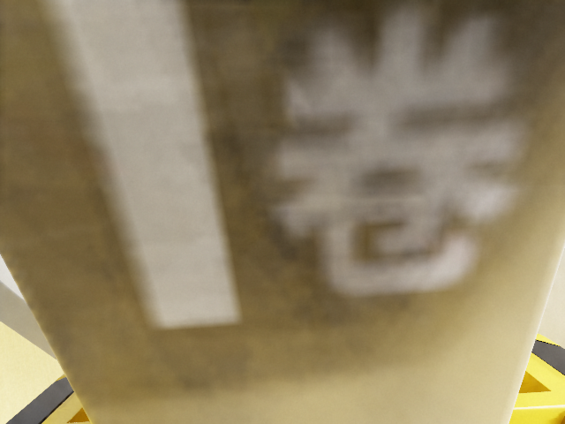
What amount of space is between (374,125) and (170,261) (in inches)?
0.58

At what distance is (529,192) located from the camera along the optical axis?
0.021 metres

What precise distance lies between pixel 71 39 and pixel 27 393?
675mm

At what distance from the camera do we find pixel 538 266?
0.023 m

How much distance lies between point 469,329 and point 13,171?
0.031 meters

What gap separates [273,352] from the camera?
0.026 metres

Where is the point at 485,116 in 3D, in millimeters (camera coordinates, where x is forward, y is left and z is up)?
(19, -11, 5)

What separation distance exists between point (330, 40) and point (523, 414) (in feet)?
0.180

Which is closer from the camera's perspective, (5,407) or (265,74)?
(265,74)

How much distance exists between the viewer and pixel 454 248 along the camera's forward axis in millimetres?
22

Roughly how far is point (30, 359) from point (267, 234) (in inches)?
27.27

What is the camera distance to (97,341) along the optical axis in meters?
0.026

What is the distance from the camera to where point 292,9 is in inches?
0.65

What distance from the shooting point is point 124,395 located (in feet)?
0.093

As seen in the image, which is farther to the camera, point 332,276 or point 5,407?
point 5,407

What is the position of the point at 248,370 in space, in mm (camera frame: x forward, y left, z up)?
(27, 3, -12)

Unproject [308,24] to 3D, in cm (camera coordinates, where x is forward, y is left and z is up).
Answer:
(1.7, -0.1, 0.9)

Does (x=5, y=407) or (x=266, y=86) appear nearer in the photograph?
(x=266, y=86)

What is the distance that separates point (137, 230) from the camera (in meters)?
0.022

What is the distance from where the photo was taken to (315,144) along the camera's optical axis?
1.9 cm
